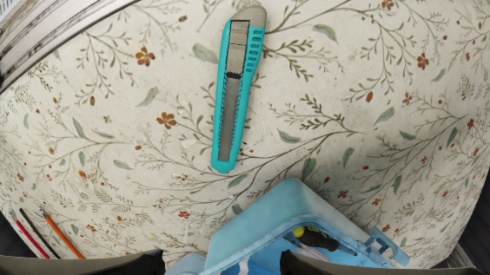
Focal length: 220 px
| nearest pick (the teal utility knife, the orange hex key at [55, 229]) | teal utility knife |
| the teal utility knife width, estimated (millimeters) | 28 |
